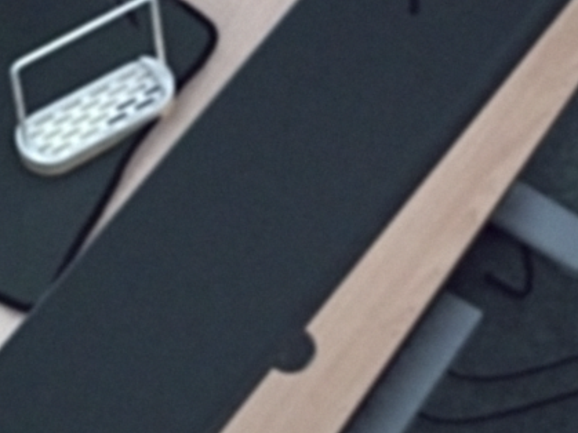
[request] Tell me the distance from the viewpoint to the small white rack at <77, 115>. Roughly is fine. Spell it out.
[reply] eleven feet
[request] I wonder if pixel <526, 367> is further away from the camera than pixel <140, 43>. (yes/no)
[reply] yes
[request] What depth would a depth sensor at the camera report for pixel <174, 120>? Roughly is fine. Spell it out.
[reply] eleven feet
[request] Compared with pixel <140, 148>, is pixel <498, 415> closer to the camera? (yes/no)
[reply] no
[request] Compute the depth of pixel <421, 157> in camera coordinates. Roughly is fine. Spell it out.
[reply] six feet
